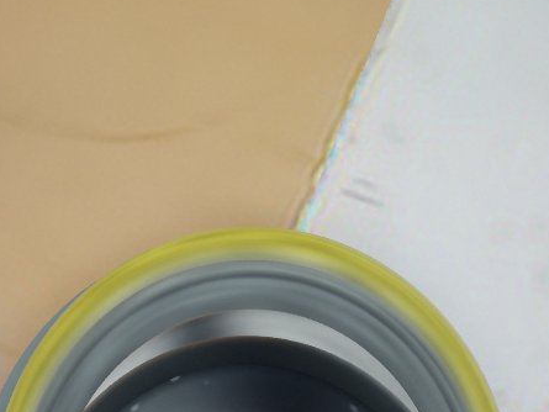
Of the spot at pixel column 360, row 378 and the spot at pixel column 401, row 375, the more distant from the viewpoint is the spot at pixel column 401, row 375.
The spot at pixel column 359, row 279 lies at roughly 16.0 centimetres from the camera.
Measured in 3D, the distance from the spot at pixel column 360, row 378 to the spot at pixel column 328, row 370 is 0.5 centimetres.
The 3D distance between the spot at pixel column 336, row 358 and the spot at pixel column 378, row 306 comes to 5.3 centimetres.
The straight-line distance between the spot at pixel column 209, row 302 and the spot at pixel column 401, row 375 is 4.1 centimetres.
The estimated depth of the spot at pixel column 328, row 370 from the camera is 9.9 centimetres.
